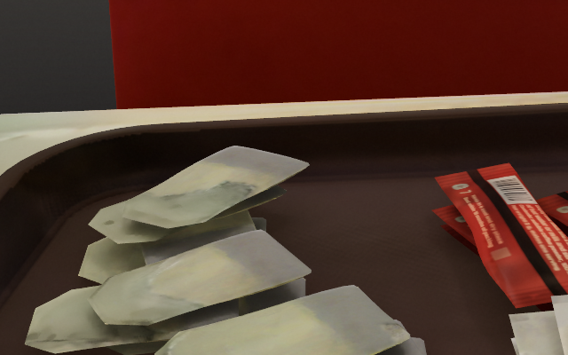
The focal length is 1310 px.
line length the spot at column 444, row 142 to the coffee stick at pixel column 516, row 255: 4.3 inches
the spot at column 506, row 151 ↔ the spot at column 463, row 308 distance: 4.1 inches
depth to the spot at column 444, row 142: 18.7 inches
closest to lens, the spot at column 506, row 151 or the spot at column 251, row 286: the spot at column 251, row 286
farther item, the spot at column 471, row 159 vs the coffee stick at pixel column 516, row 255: the spot at column 471, row 159
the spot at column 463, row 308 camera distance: 15.1 inches
